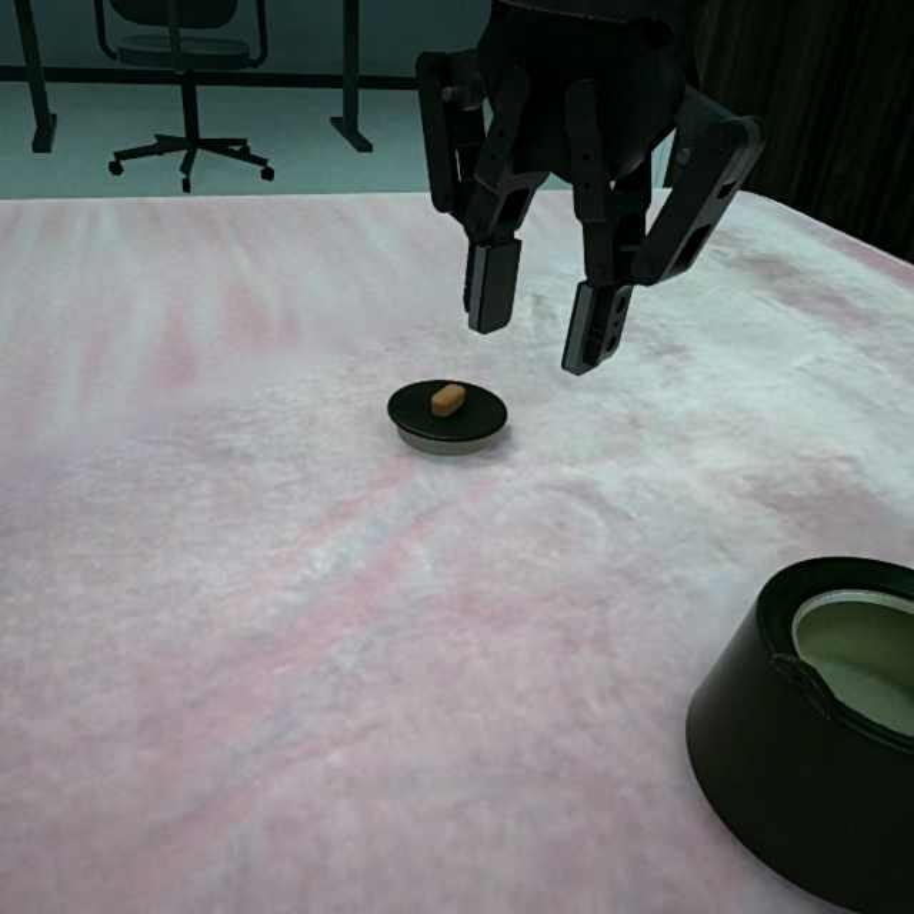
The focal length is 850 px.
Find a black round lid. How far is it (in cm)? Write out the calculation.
Position in the image: (470, 430)
Opposite edges: (390, 418), (506, 418)
Span in pixels = 506 - 390 = 116 px
Physical span ≈ 5.6 cm
Distance from the camera = focal length × physical span / span in pixels = 850 × 5.6 / 116 = 41.0 cm
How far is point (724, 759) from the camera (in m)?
0.239
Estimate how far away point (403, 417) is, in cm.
40.1
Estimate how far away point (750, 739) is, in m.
0.230
